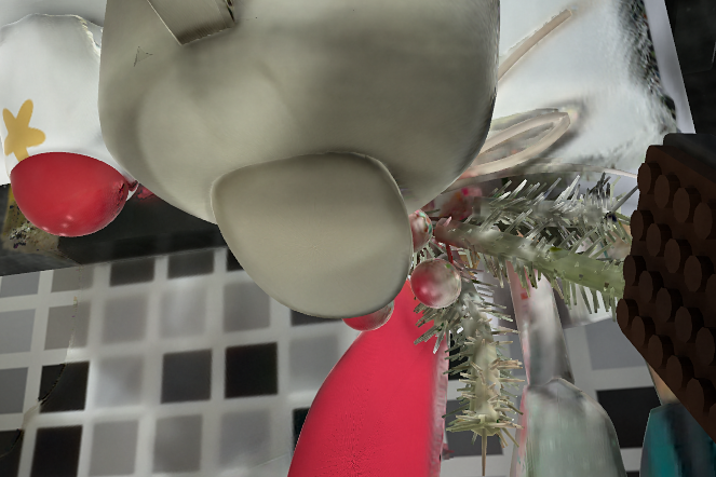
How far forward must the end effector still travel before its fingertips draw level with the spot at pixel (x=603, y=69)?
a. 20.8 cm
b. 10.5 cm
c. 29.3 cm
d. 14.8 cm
d. 14.8 cm

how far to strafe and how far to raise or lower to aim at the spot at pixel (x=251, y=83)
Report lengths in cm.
left by 0.1 cm; up by 0.9 cm

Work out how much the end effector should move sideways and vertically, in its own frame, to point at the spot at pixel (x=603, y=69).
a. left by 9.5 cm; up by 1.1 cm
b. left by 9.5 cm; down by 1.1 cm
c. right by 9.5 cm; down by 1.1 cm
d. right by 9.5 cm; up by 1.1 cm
c. right by 9.5 cm; down by 1.1 cm

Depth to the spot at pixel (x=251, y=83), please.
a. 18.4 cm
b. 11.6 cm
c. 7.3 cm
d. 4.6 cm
b. 11.6 cm

